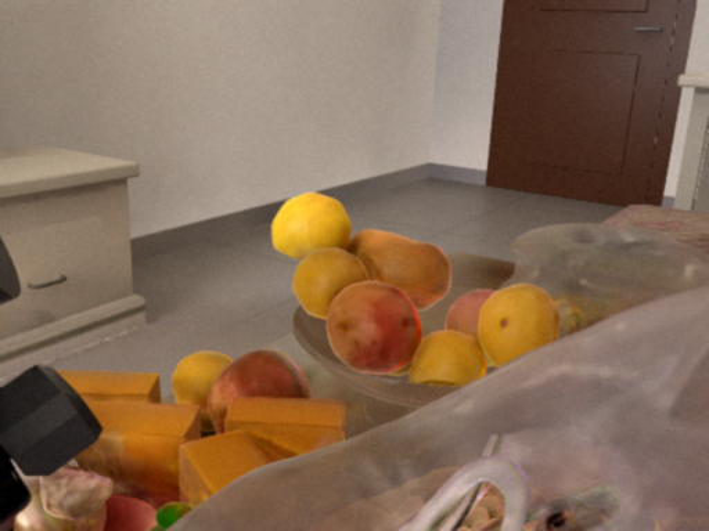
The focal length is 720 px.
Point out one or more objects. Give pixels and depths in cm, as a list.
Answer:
- round reddish fruit [370,335]: 63.6 cm

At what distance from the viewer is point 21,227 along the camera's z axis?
5.735 feet

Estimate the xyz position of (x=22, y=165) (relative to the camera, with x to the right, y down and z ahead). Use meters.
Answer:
(-0.862, -0.261, 1.878)

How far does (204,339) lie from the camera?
2.024 metres

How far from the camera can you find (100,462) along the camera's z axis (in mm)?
526

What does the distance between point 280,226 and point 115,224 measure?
135.4cm

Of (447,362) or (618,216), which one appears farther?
(618,216)

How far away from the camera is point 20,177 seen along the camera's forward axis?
1727mm

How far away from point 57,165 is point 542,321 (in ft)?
5.306

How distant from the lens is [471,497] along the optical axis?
0.979 ft

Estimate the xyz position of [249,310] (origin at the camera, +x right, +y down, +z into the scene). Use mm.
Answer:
(-326, 140, 2250)

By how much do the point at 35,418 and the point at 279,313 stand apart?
75.16 inches

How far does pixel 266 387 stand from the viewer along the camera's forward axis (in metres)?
0.609

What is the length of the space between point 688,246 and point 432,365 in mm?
1224

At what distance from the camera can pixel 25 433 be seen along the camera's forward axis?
1.077ft

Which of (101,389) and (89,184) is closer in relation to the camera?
(101,389)

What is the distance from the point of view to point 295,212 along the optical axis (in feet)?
2.485

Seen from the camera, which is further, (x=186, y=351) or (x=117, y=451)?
(x=186, y=351)
